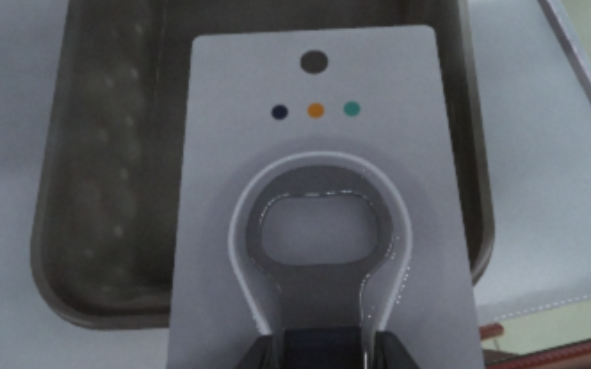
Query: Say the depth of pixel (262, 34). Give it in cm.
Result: The depth is 13.4 centimetres.
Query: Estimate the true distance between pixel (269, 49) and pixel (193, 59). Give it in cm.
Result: ~2.3 centimetres
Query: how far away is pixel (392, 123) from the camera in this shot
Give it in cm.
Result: Depth: 12.2 centimetres.
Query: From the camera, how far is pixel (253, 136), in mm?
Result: Somewhere near 124 millimetres.
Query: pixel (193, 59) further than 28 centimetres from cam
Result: No
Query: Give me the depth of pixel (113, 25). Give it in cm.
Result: Somewhere near 24.8 centimetres.
